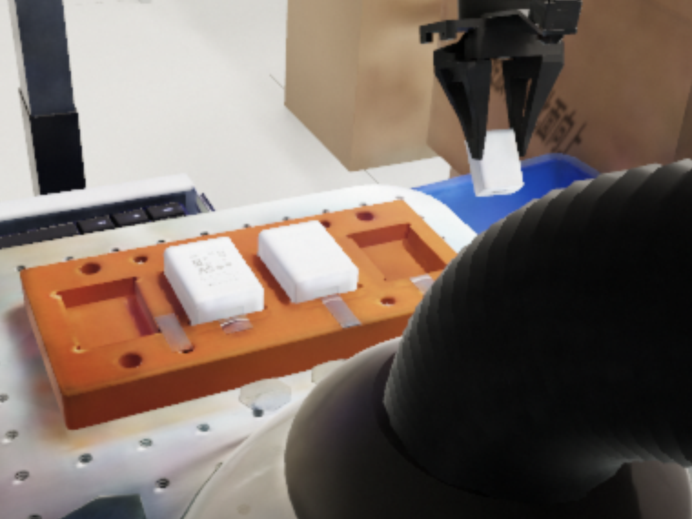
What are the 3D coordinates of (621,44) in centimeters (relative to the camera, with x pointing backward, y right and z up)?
(-104.6, 30.2, 23.5)

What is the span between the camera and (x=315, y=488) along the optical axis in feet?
0.941

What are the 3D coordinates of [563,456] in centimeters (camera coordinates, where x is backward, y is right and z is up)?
(-24.7, 5.8, -5.2)

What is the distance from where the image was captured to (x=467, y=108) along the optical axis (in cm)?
72.8

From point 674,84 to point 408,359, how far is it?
2.643 ft

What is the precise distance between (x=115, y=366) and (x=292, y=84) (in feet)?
6.839

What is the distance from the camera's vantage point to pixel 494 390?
0.801 ft

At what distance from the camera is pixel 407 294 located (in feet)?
1.489

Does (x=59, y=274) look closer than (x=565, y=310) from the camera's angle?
No

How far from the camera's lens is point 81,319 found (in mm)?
437

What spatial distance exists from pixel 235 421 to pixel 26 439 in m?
0.086

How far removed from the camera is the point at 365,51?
6.738 ft

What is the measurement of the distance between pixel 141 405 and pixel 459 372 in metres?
0.192

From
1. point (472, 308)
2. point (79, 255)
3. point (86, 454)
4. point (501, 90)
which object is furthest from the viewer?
point (501, 90)

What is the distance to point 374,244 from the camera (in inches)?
20.01

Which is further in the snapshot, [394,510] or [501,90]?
[501,90]

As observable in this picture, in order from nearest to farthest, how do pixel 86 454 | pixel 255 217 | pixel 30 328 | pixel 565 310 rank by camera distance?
pixel 565 310 → pixel 86 454 → pixel 30 328 → pixel 255 217

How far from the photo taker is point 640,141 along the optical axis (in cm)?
104.5

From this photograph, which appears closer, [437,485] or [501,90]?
[437,485]

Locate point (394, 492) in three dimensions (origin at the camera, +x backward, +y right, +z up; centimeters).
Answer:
(-27.2, 1.4, -6.8)

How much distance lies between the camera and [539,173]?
1083mm

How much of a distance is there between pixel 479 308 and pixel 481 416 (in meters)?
0.030

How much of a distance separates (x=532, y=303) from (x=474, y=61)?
0.474m
